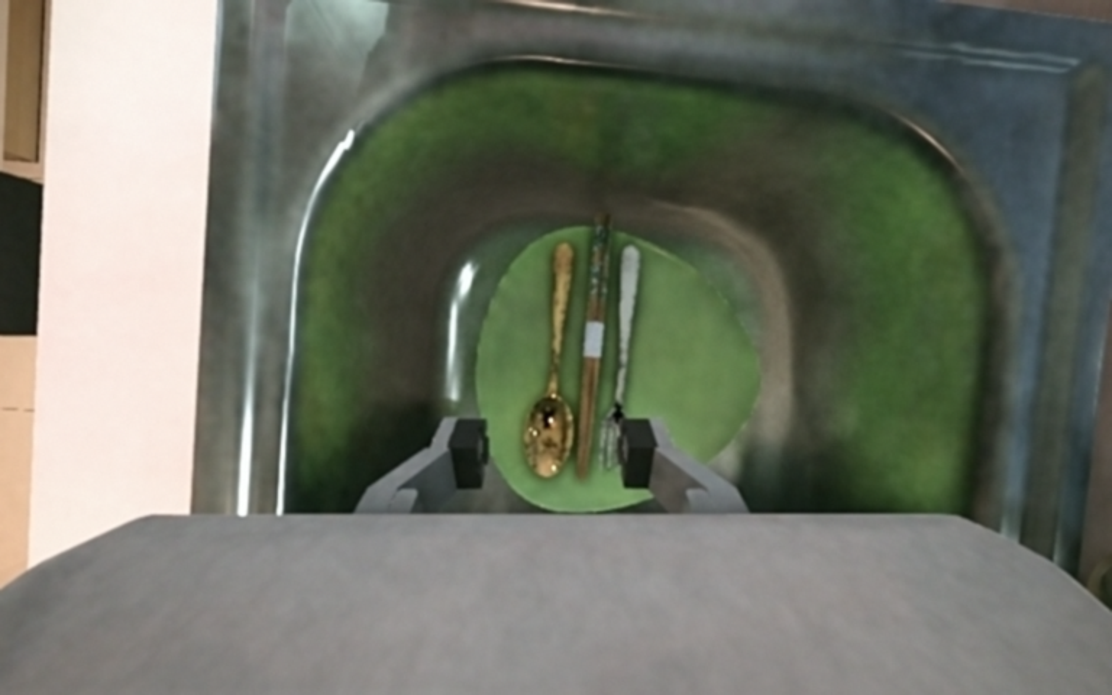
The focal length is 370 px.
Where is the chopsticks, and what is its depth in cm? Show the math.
Pixel: (597, 300)
Edges: (581, 479), (604, 215)
Apparent size = sqrt((604 - 581)^2 + (479 - 215)^2) = 265 px
True size ≈ 22.0 cm
Distance from the camera = focal length * true size / apparent size = 370 * 22.0 / 265 = 30.7 cm
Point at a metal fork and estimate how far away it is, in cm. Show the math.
Pixel: (630, 271)
Edges: (607, 470), (635, 246)
Apparent size = sqrt((635 - 607)^2 + (470 - 246)^2) = 226 px
True size ≈ 19.2 cm
Distance from the camera = focal length * true size / apparent size = 370 * 19.2 / 226 = 31.4 cm
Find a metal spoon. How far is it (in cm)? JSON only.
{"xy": [545, 433], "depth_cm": 31.7}
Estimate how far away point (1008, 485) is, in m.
0.19
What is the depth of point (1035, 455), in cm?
18.7
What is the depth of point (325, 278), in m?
0.19
